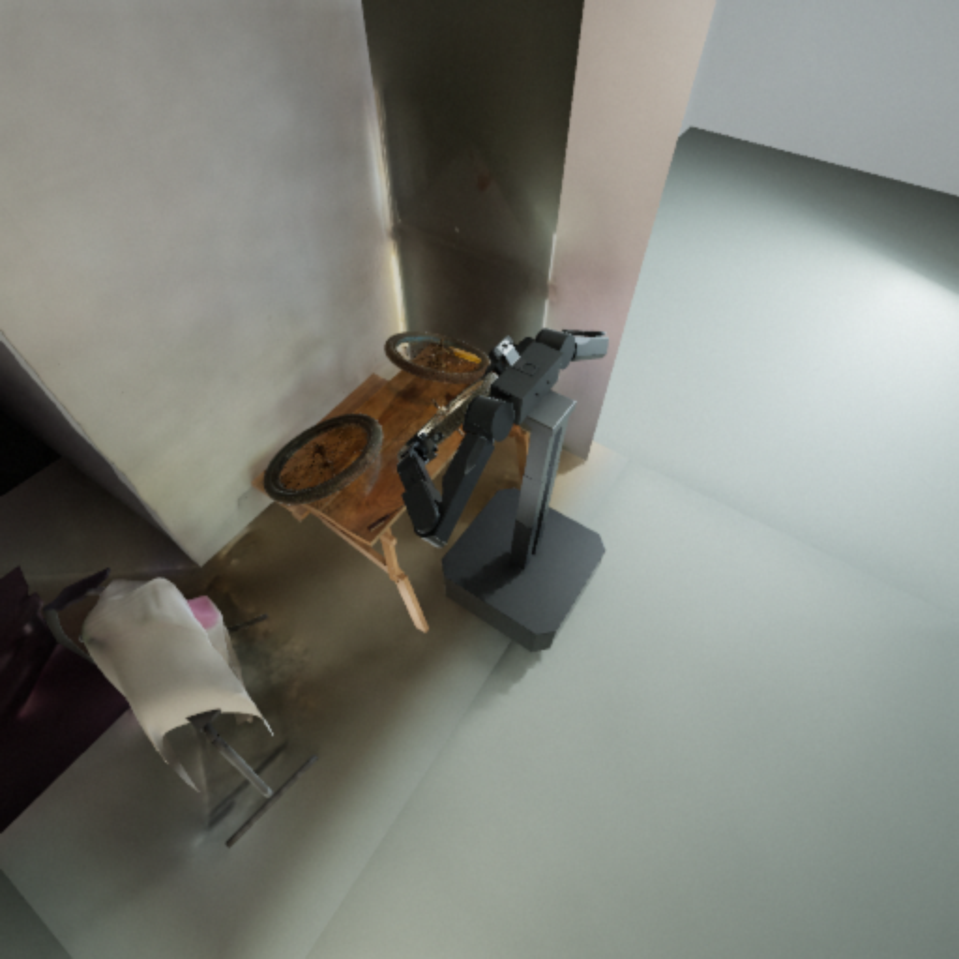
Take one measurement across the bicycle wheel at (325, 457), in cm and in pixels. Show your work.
Physical size ≈ 49.6 cm
Opposite edges: (264, 489), (381, 430)
Apparent size = √((381 − 264)² + (489 − 430)²) = 131 px
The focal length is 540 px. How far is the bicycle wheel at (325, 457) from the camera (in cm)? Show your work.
Distance = focal length × physical size / apparent size = 540 × 49.6 / 131 = 204.5 cm
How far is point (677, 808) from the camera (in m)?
2.110
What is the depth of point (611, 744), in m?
2.242
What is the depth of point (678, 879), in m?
1.974
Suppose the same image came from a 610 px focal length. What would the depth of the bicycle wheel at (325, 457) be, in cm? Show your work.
Distance = focal length × physical size / apparent size = 610 × 49.6 / 131 = 231.0 cm
